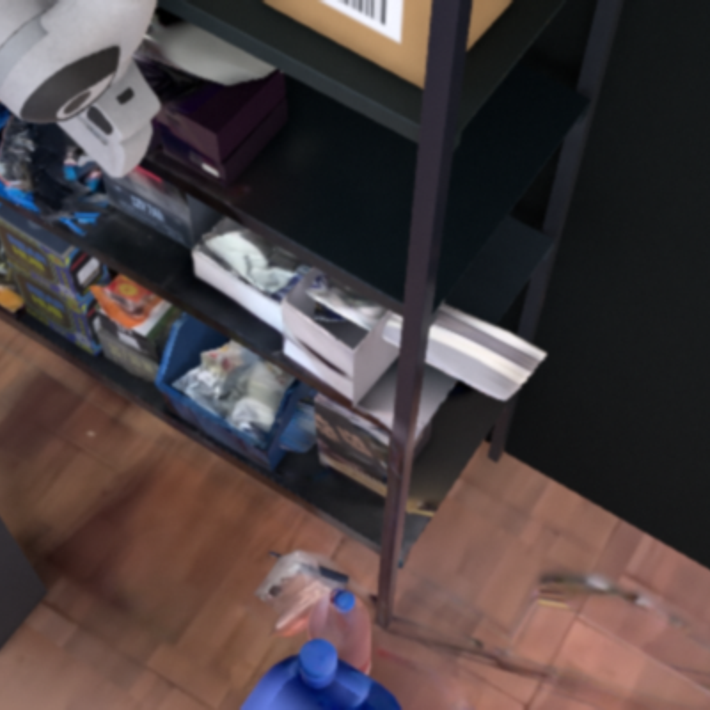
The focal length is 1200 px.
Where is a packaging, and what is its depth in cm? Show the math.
Location: (476, 341)
Edge pixels: (465, 383), (494, 326)
Span in pixels = √((494 − 465)² + (383 − 326)²) = 64 px
Actual span ≈ 9.0 cm
Depth = focal length × actual span / span in pixels = 1200 × 9.0 / 64 = 168.8 cm
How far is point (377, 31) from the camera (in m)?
1.10
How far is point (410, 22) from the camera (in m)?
1.06
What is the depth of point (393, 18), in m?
1.07
